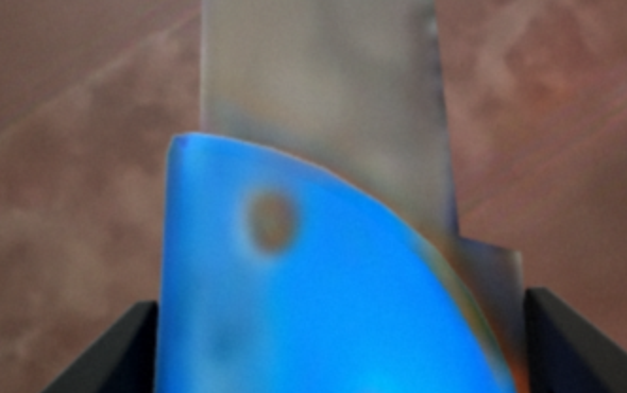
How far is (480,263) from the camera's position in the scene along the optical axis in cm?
10.8

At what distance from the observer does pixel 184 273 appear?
101 millimetres

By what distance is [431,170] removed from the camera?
0.110 meters

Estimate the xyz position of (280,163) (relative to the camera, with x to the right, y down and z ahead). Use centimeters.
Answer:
(-0.5, -0.5, 10.3)

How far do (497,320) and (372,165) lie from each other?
3.0 cm

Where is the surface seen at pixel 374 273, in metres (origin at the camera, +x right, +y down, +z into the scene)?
(0.009, 0.011, 0.101)

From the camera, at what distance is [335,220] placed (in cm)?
10.2

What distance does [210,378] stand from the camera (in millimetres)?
99

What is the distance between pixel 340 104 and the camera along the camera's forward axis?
11.1cm

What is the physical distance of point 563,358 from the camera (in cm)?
8.9

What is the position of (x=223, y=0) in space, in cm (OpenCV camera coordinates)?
(-1.4, -3.1, 11.3)

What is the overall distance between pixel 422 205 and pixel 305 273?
2.2 cm

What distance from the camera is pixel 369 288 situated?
10.1 centimetres

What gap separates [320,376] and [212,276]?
0.79 inches

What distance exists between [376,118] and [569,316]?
0.040 m

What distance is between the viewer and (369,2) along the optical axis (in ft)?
0.369

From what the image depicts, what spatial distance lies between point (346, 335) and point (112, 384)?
3.1 centimetres

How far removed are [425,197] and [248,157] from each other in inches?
1.09
